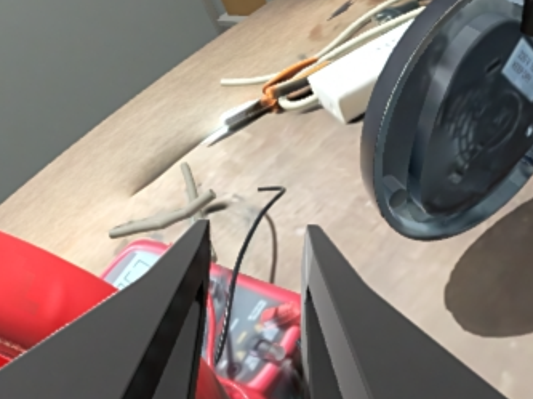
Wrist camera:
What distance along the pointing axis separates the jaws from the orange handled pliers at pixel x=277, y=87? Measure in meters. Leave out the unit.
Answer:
0.383
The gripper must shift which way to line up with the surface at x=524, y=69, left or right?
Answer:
right
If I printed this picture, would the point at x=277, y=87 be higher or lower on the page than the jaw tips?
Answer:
higher
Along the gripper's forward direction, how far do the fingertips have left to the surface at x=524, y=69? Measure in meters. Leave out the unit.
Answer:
0.129
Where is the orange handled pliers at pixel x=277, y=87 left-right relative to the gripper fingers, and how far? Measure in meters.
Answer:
right by 0.008
